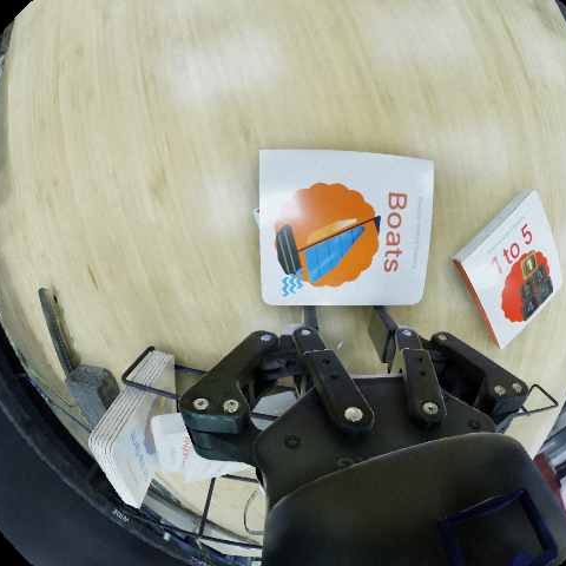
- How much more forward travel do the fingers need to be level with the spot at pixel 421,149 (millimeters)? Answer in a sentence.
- The remaining forward travel before the fingers are even with the spot at pixel 421,149 is 5 mm.
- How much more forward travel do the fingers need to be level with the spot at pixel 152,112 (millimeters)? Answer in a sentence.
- The remaining forward travel before the fingers are even with the spot at pixel 152,112 is 5 mm.
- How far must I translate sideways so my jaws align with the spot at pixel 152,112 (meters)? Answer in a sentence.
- For the fingers to line up with the spot at pixel 152,112, the hand should shift 0.124 m to the left.
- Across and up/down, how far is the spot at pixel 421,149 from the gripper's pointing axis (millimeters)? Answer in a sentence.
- The sideways and vertical offset from the gripper's axis to the spot at pixel 421,149 is 48 mm to the right and 109 mm up.
